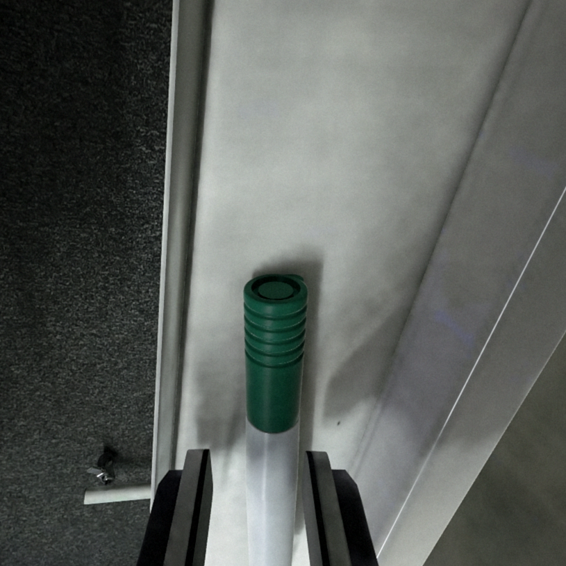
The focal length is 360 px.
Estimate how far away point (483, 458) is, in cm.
10.9
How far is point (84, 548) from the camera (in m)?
1.19
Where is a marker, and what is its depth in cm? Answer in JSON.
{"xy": [271, 492], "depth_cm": 11.2}
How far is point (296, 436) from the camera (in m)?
0.11
